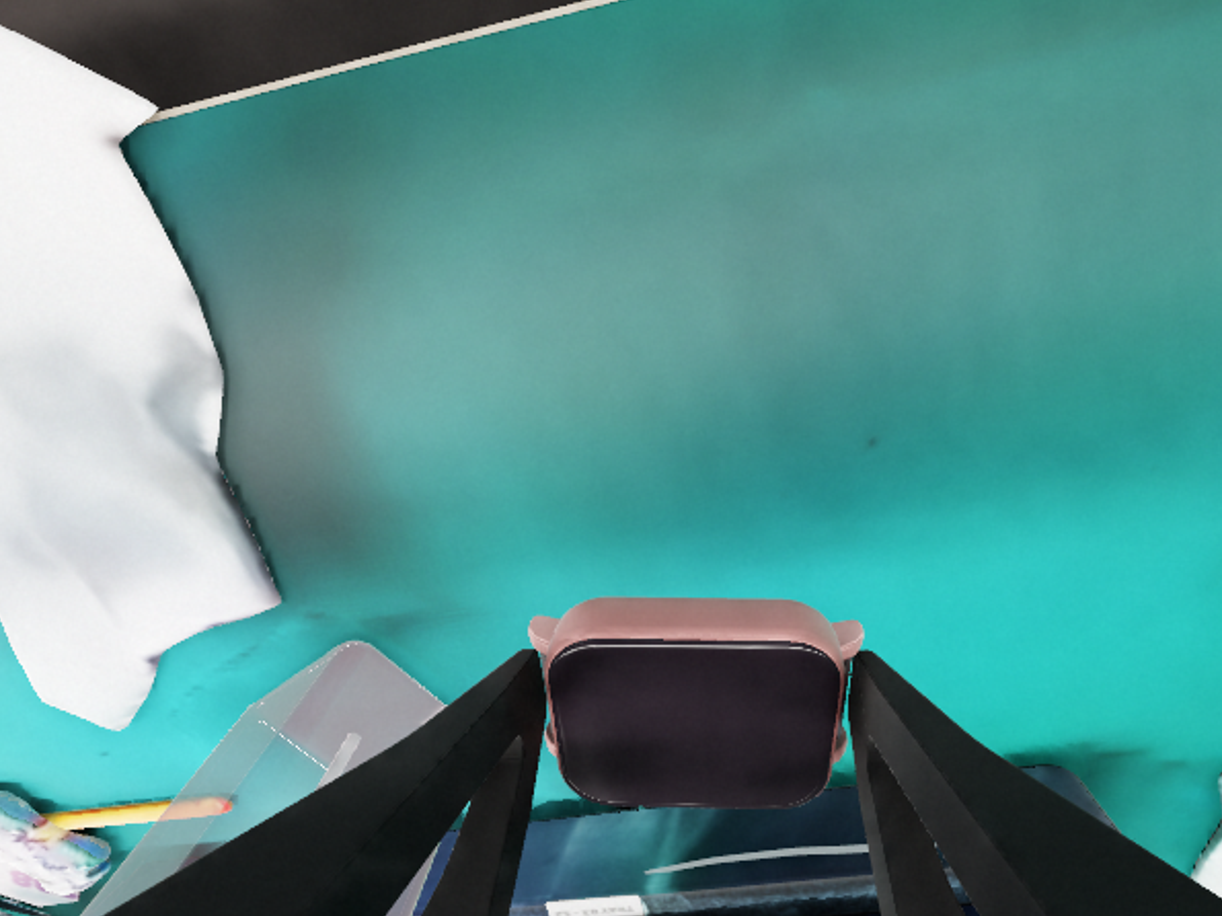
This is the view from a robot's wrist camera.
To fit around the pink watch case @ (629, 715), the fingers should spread 4.6 centimeters.
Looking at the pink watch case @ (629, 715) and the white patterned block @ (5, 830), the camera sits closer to the pink watch case.
